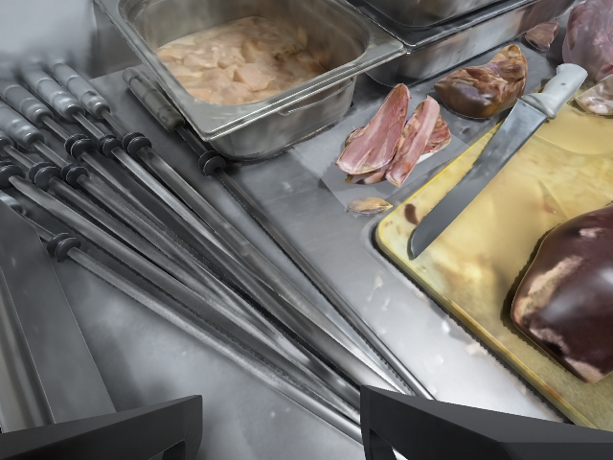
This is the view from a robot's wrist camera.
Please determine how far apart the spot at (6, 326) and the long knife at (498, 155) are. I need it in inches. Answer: 18.3 inches
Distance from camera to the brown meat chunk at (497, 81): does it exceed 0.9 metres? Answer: no
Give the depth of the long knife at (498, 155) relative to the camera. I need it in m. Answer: 0.387 metres
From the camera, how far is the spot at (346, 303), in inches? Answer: 12.1 inches
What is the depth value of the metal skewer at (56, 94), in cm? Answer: 42.1 centimetres
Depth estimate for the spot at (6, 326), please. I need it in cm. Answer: 15.1 centimetres
